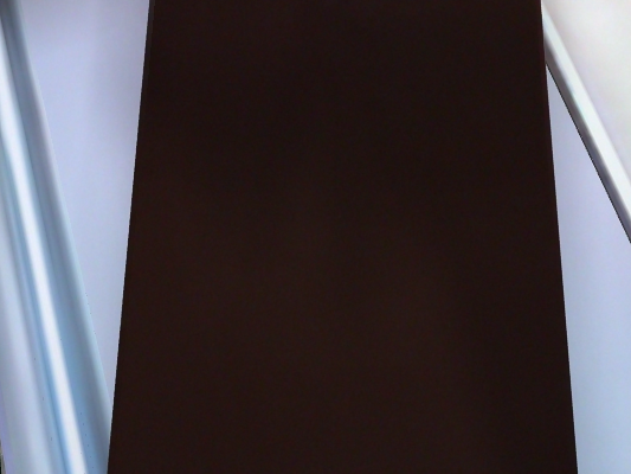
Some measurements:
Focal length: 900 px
### whether point (407, 307) is farther from the viewer than point (180, 4)
No.

### From the camera, how far is point (234, 206)?
Its depth is about 16.1 centimeters.

### Can you tell if point (423, 430) is more than 7 centimeters away from the camera?
Yes.

### Is point (132, 235) more distant from the camera than 10 centimeters?
Yes.

### what's the real distance point (407, 307) to point (132, 235)
About 5.0 centimeters apart.

### Has point (452, 185) got more than 30 centimeters of space between it and the camera?
No.

### Give the depth of point (259, 198) relative to the camera.
16.1 centimeters, roughly.

